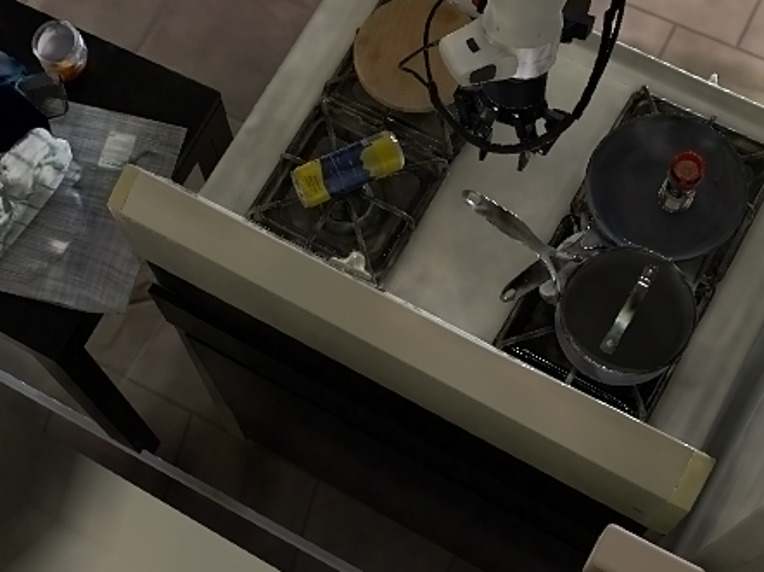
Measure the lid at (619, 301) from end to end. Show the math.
Physical span ≈ 16.5 cm
Endpoints: (580, 262), (677, 359)
Apparent span = √((677 − 580)² + (359 − 262)²) = 137 px
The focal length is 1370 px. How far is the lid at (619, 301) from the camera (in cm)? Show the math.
Distance = focal length × physical span ÷ apparent span = 1370 × 16.5 ÷ 137 = 165.0 cm
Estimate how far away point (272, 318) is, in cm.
172.7
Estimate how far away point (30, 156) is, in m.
2.102
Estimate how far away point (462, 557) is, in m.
2.577
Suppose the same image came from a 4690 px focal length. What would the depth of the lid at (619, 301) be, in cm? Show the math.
Distance = focal length × physical span ÷ apparent span = 4690 × 16.5 ÷ 137 = 564.9 cm
